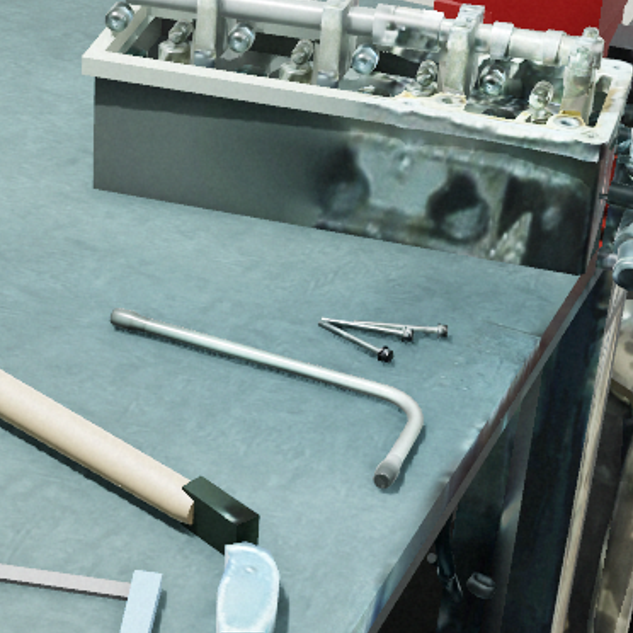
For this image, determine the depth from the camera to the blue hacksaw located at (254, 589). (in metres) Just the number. 1.12
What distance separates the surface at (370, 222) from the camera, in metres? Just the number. 1.49
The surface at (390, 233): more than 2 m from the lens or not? No.
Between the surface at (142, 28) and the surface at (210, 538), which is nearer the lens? surface at (210, 538)
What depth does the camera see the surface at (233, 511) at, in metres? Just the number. 1.17
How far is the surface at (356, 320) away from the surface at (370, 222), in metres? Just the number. 0.12
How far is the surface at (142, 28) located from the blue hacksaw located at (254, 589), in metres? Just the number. 0.56
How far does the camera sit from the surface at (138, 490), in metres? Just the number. 1.20
